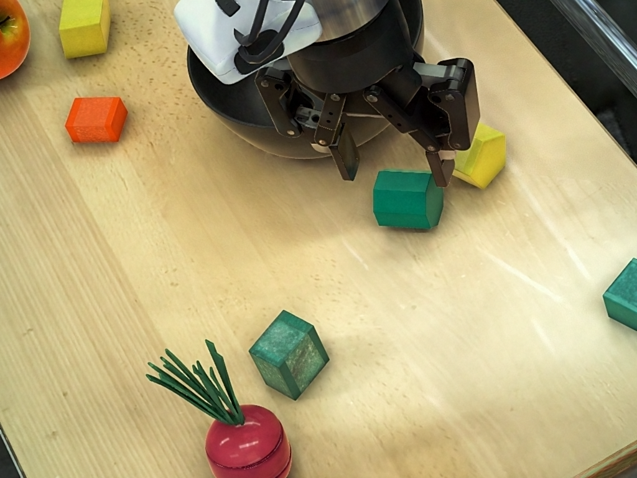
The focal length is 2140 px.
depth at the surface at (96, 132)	1.55 m
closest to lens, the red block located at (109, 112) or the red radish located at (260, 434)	the red radish
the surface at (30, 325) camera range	1.47 m
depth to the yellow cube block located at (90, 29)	1.60 m
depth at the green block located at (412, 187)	1.41 m
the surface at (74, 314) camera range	1.47 m
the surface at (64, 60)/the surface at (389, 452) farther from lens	the surface at (64, 60)
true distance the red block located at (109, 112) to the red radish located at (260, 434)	0.35 m
